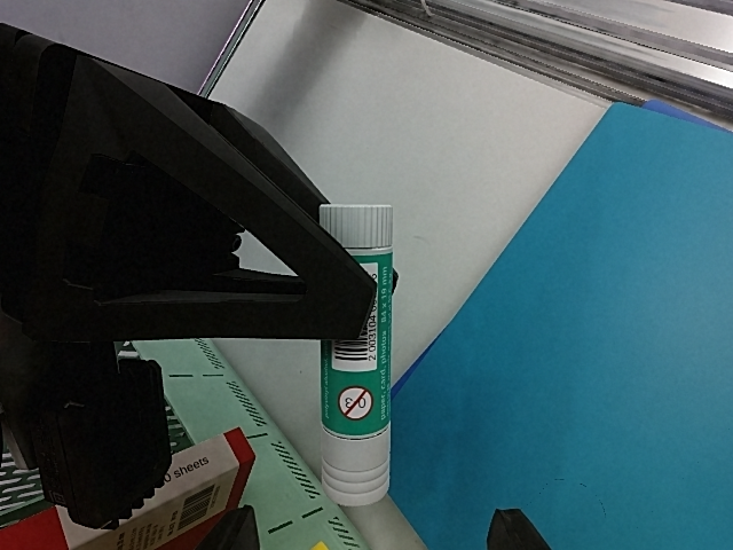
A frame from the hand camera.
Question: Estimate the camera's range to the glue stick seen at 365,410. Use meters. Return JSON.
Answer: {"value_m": 0.109}

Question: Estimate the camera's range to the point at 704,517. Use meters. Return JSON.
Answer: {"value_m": 0.203}

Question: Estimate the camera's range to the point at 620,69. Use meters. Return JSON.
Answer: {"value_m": 0.297}

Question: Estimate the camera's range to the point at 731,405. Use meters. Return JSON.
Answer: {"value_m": 0.207}

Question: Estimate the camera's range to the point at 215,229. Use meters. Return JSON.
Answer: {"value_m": 0.136}

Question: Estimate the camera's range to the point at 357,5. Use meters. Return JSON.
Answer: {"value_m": 0.445}

